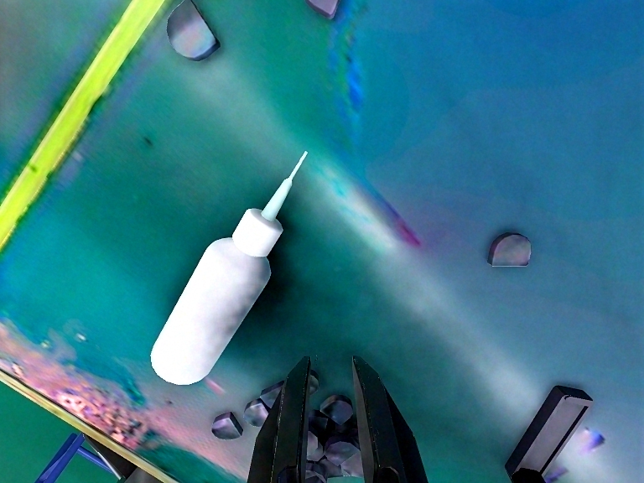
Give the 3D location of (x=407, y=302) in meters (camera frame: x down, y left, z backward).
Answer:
(0.034, -0.048, -0.154)

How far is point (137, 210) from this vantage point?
141mm

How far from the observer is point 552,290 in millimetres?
150

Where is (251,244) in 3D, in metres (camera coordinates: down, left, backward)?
(0.001, 0.031, -0.118)

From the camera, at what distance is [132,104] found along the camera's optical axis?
12.6 centimetres

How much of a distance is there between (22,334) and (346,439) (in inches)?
8.20

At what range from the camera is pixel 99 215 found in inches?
5.62

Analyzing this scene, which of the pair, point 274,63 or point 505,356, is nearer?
point 274,63

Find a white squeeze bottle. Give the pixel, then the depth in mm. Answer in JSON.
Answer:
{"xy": [242, 260], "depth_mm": 119}

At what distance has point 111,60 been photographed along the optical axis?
12.1 centimetres

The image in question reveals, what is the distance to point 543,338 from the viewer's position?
159 mm

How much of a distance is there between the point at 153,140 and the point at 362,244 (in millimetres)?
114

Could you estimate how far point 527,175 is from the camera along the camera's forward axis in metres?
0.131

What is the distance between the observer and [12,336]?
0.168 meters

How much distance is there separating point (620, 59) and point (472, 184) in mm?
74

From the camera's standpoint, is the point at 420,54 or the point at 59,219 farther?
the point at 59,219

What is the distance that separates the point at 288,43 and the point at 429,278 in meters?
0.132

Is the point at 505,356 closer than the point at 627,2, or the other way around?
the point at 627,2
